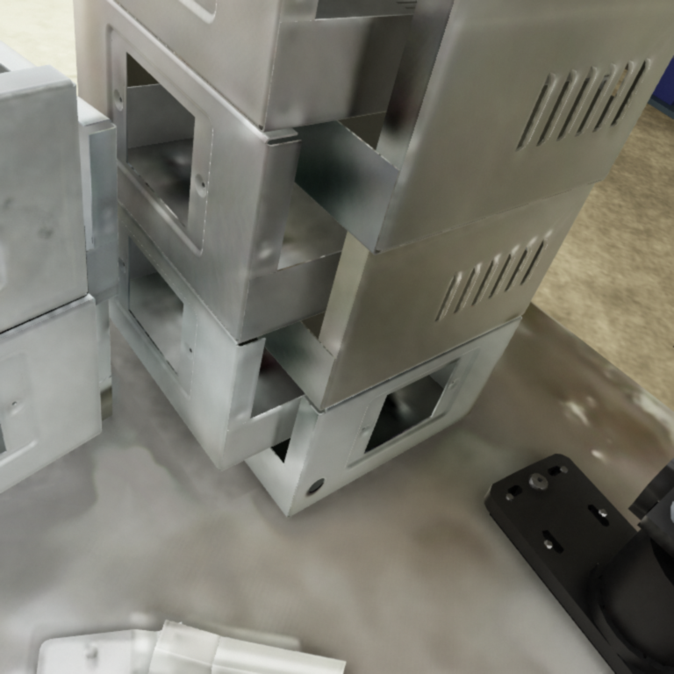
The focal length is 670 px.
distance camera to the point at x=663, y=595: 30.9 cm
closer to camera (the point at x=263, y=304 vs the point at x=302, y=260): the point at x=263, y=304
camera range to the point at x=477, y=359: 39.1 cm
